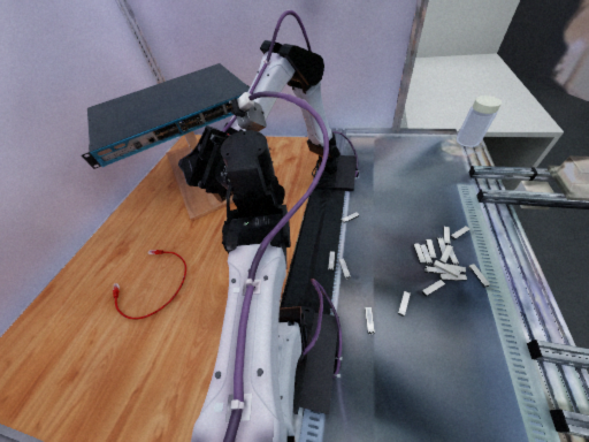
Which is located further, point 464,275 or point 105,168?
point 105,168

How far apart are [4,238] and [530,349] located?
4.171 feet

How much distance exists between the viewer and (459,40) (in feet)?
5.199

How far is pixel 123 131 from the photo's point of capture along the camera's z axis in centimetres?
64.0

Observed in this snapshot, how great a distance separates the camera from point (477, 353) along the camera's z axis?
502 mm

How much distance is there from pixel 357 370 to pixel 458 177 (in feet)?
2.258

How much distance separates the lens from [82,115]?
32.27 inches

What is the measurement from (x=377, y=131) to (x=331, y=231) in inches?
22.36

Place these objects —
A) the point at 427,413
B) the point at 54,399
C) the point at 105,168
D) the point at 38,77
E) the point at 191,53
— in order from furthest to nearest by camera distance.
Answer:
the point at 191,53
the point at 105,168
the point at 38,77
the point at 54,399
the point at 427,413

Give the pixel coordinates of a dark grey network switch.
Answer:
(134, 134)

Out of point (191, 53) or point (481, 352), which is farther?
point (191, 53)

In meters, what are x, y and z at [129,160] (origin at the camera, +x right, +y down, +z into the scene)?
(-0.668, -0.244, 1.004)

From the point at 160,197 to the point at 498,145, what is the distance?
181.2cm

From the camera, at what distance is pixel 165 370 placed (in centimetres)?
55.4

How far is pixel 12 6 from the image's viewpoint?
0.636 m

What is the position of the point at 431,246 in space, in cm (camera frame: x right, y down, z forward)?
(36.6, 6.9, 66.0)

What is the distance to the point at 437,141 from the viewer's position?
37.95 inches

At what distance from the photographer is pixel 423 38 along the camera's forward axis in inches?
63.46
